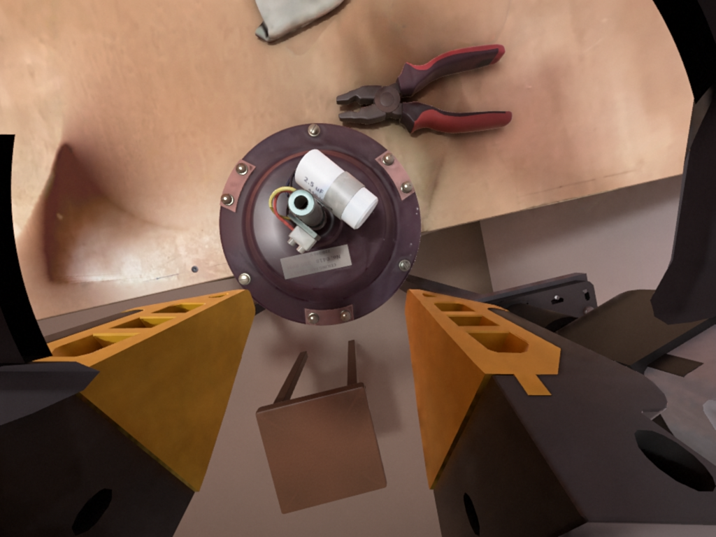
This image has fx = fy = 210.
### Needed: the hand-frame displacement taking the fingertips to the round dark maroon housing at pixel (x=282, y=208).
left: 4.7 cm; up: 1.8 cm; forward: 9.1 cm

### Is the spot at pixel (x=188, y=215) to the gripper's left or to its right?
left

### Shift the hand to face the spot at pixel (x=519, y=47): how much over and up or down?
right: 19.9 cm; up: 15.8 cm

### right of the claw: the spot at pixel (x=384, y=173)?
yes

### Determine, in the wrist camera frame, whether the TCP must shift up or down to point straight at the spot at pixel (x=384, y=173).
up

